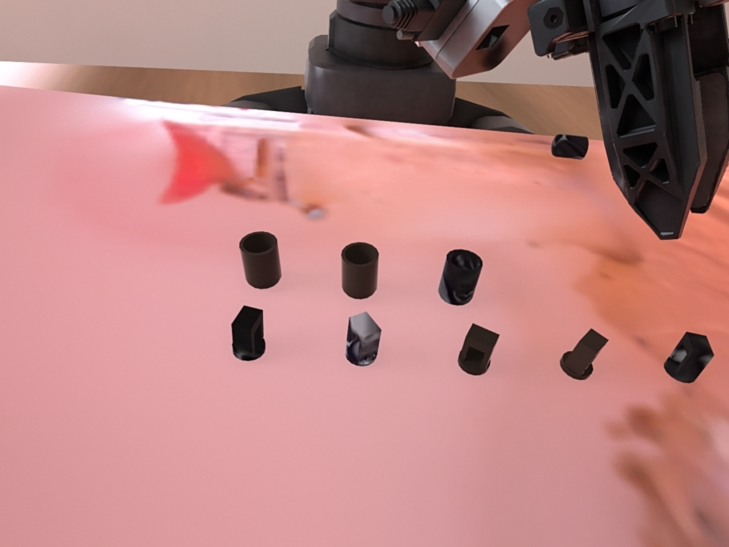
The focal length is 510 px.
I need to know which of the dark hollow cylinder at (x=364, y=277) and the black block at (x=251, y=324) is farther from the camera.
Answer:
the dark hollow cylinder
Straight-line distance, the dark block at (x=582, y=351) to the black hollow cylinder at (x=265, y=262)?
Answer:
around 4.7 inches
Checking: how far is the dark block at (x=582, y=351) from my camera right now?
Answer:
around 7.1 inches
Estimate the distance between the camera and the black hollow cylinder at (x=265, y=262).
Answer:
around 7.7 inches
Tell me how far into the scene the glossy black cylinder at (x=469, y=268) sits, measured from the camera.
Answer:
around 8.3 inches
